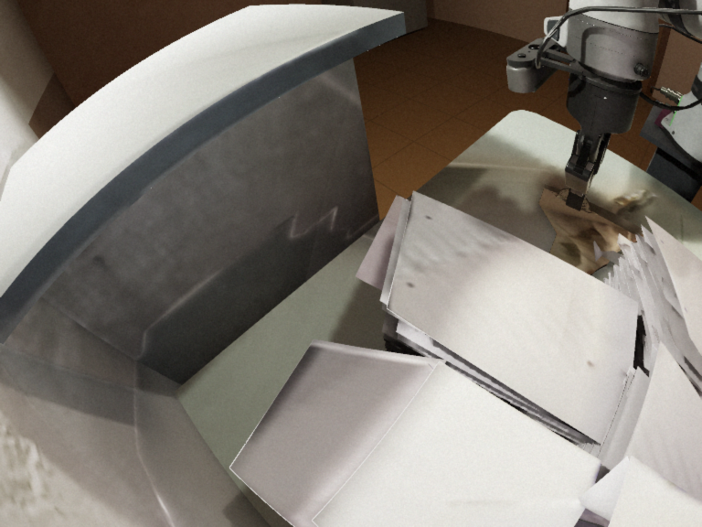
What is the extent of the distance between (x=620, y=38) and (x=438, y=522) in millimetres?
345

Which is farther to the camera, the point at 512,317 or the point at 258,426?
the point at 512,317

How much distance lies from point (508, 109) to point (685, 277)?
1980mm

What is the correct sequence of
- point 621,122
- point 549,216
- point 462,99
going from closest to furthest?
1. point 621,122
2. point 549,216
3. point 462,99

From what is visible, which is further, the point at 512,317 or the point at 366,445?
the point at 512,317

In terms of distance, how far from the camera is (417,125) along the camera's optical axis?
178.8 centimetres

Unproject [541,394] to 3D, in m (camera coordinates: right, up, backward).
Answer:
(0.113, -0.078, -0.170)

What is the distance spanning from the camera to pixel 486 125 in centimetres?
170.8

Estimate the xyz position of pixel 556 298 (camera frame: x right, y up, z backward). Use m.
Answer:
(0.149, -0.026, -0.215)

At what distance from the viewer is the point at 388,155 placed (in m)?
1.667

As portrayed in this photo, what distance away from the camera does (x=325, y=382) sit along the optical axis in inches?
7.46

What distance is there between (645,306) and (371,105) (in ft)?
6.751

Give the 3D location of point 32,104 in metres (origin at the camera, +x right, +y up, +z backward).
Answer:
(-0.760, 0.379, -0.490)

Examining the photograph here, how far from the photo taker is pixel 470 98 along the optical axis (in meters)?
1.904

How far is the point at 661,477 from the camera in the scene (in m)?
0.081

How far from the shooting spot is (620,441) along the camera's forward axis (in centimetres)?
14.0

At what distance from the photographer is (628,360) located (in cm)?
18.8

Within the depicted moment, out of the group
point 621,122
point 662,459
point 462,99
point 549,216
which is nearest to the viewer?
point 662,459

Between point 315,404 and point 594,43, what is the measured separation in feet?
1.121

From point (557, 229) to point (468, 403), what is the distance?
0.310 metres

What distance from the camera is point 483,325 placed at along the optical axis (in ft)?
0.635

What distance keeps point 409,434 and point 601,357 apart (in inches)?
6.01

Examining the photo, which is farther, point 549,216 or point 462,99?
point 462,99
